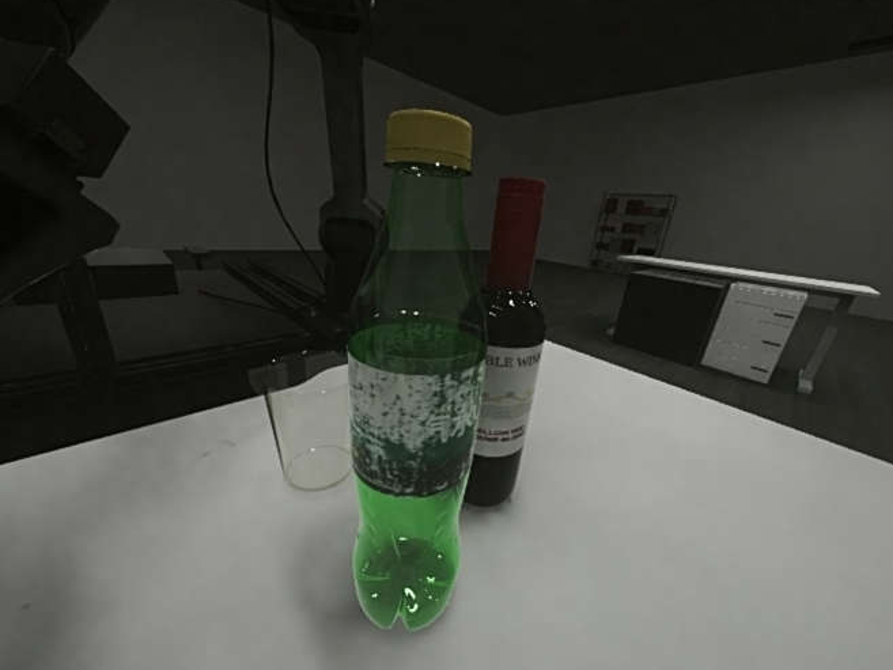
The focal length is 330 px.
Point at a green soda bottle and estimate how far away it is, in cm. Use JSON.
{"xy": [427, 254], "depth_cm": 11.7}
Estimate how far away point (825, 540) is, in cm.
26.1
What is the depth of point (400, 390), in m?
0.12
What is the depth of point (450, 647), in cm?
17.4
